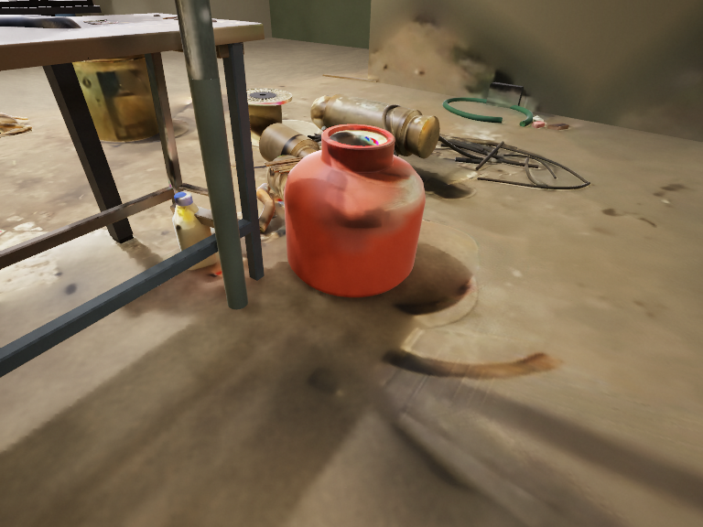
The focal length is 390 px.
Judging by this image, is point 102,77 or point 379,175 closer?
point 379,175

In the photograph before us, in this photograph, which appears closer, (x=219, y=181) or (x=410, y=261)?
(x=219, y=181)

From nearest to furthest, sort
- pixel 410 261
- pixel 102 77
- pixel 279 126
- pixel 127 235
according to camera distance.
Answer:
pixel 410 261 < pixel 127 235 < pixel 279 126 < pixel 102 77

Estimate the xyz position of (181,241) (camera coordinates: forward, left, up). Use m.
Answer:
(0.921, 0.404, 0.051)

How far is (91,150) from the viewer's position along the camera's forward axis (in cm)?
91.4

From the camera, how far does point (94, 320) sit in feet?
2.070

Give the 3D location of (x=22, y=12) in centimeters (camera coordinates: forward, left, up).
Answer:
(71.9, 61.1, 46.6)

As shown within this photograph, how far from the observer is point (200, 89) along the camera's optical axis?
0.586m

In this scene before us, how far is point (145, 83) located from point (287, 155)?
0.846 m

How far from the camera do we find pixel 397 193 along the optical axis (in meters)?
0.814

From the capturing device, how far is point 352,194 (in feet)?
2.587

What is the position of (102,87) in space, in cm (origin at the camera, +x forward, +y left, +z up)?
(151.2, 97.0, 68.8)

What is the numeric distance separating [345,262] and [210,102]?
40.7 cm

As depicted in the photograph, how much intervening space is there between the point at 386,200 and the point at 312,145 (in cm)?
67.6

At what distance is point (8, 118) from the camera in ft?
5.567

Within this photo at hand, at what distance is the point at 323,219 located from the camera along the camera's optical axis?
802mm

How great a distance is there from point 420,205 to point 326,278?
0.885 ft

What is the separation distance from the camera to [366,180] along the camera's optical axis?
808 millimetres

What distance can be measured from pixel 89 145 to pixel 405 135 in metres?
0.901

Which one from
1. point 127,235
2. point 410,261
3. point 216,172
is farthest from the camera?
point 127,235

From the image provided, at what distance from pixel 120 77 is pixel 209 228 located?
1.031 m

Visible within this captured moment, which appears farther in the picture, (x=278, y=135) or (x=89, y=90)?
(x=89, y=90)

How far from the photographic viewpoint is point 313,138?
1766 mm
